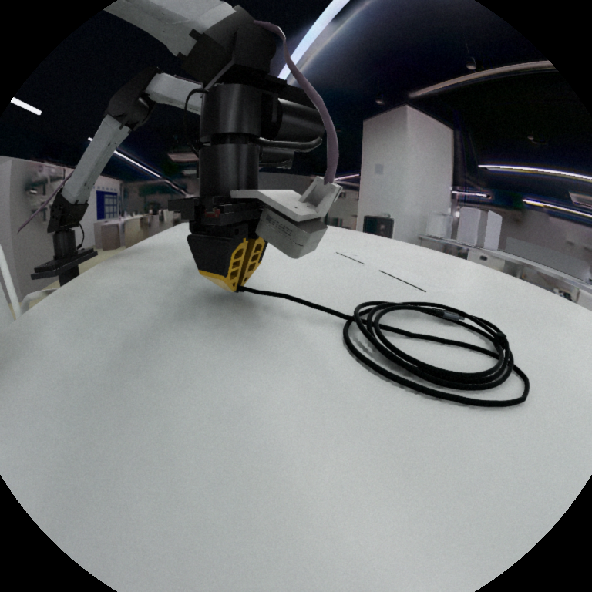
Query: what depth is the spot at pixel <112, 444> at
Result: around 0.070 metres
Query: I need to know which of the spot at pixel <55, 324> and the spot at pixel <330, 482> is farther from the camera.
Result: the spot at pixel <55, 324>
Query: please estimate depth for the spot at pixel <27, 317>
Result: around 0.147 metres
Query: Tell me the depth offset from the spot at pixel <496, 381> to the spot at pixel <281, 195>.
Result: around 0.058 metres
Query: How far off is the spot at pixel <321, 214> from whoever took this picture?
Result: around 0.184 metres
